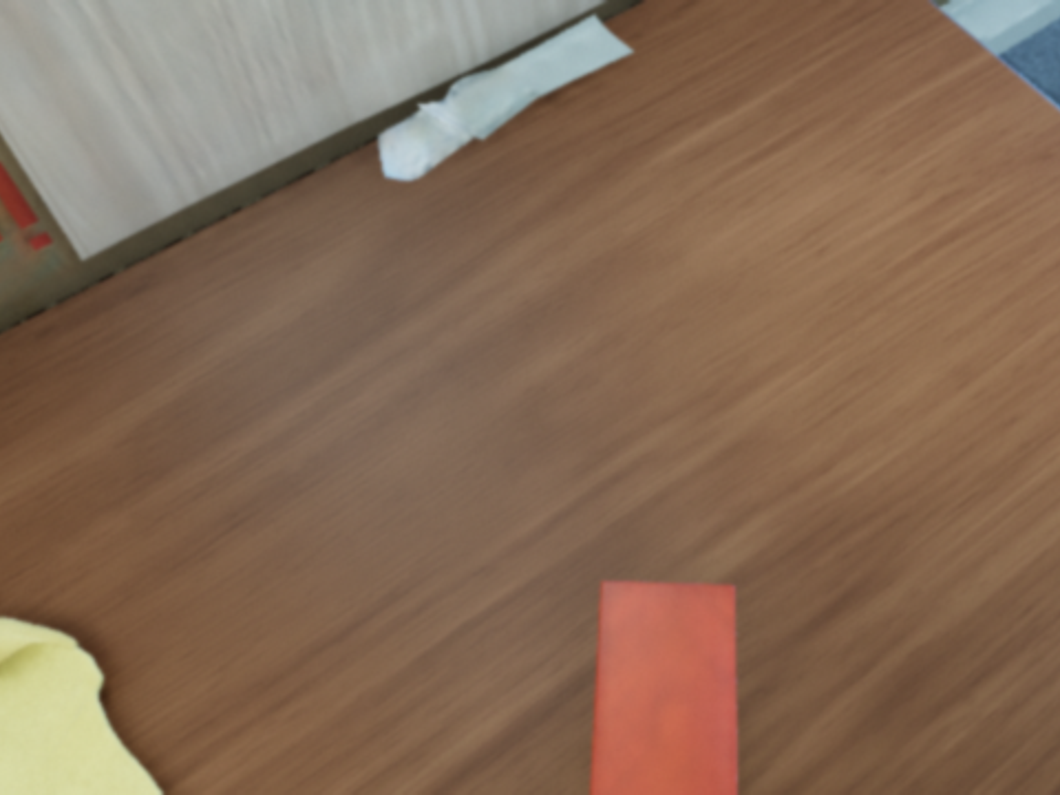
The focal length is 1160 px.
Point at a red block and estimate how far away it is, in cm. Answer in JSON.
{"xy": [692, 709], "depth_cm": 22.9}
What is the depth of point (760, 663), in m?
0.298
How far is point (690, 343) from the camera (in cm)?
34.7
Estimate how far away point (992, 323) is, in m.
0.353
